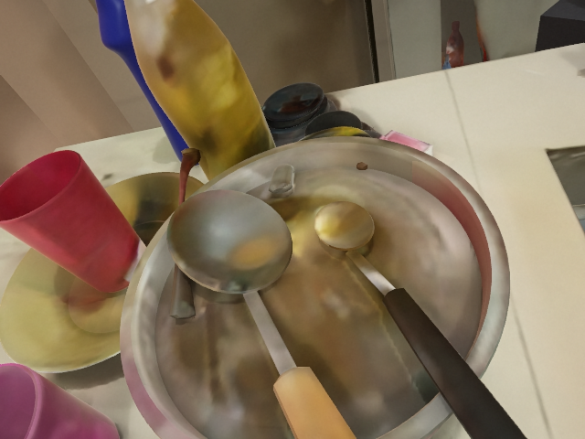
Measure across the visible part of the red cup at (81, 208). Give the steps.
Physical size ≈ 7.7 cm
Edges: (49, 259), (99, 181)
Size in pixels = √((99 - 49)² + (259 - 181)²) = 93 px
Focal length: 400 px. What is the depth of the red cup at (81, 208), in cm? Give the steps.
Distance = focal length · physical size / size in pixels = 400 · 7.7 / 93 = 33.1 cm
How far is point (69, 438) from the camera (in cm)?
24.1
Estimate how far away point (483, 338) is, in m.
0.176
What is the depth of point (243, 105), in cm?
32.9
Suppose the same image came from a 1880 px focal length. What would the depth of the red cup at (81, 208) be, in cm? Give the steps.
Distance = focal length · physical size / size in pixels = 1880 · 7.7 / 93 = 155.7 cm
